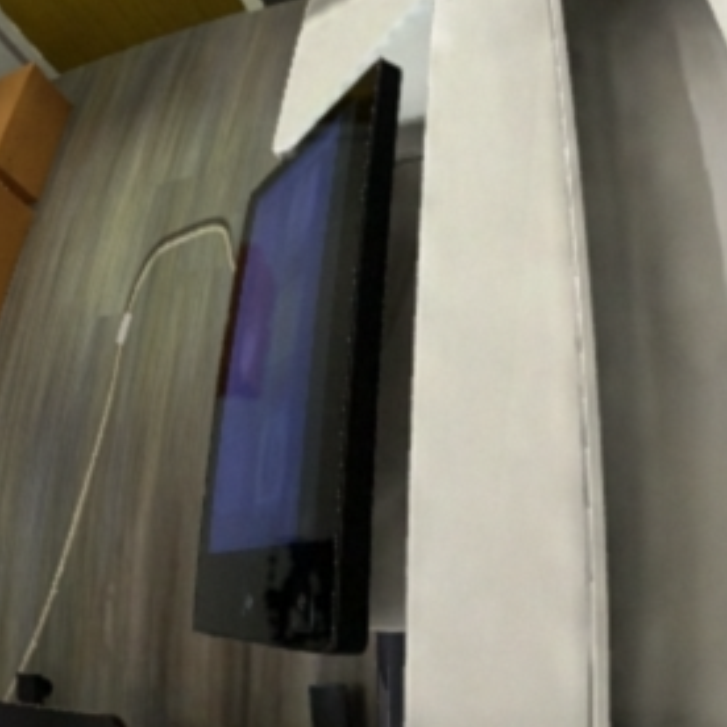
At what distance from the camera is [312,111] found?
0.432m

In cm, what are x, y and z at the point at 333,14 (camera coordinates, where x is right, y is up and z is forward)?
(-2.8, 24.7, 46.6)

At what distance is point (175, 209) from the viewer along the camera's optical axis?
193.5cm

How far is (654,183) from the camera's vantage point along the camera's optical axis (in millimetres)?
168

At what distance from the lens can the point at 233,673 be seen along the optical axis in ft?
4.488

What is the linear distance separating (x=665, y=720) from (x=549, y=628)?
40 millimetres

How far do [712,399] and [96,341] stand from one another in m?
1.898

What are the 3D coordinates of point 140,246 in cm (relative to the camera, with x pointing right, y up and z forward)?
(-63.6, 31.7, 193.1)

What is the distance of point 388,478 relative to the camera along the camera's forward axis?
340mm

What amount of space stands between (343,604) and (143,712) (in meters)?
1.434

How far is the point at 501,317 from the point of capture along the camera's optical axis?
0.419 ft

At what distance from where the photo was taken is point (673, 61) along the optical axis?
184 mm

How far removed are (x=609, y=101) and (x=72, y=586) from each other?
5.700 feet

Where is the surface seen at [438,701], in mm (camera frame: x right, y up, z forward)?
(11, -56, 107)

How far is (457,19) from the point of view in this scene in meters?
0.161

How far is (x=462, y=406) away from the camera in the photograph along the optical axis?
4.91 inches
